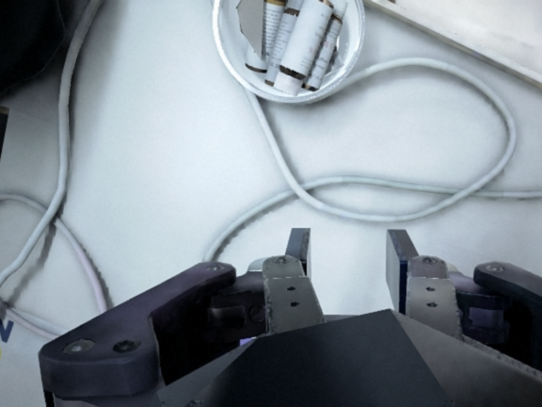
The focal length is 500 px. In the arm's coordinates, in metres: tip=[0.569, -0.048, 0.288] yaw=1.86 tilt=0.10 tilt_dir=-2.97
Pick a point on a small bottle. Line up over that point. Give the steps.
Small bottle: pixel (302, 50)
Where the gripper would land: (334, 183)
Gap right in the image ≈ -0.027 m
Gap up in the image ≈ 0.110 m
Image right, in the arm's axes = (cos(yaw), sin(yaw)) = (cos(1.86), sin(1.86)) = (-0.285, 0.958)
Image up, in the arm's axes = (-sin(yaw), cos(yaw)) = (-0.958, -0.285)
Move = gap right × image right + gap up × image up = -0.027 × (-0.285, 0.958) + 0.110 × (-0.958, -0.285) = (-0.098, -0.057) m
New position = tip + move = (0.569, -0.048) + (-0.098, -0.057) = (0.471, -0.105) m
Length of the move = √((-0.098)² + (-0.057)²) = 0.113 m
Lined up before moving (within 0.02 m)? 0.113 ≥ 0.02, so no
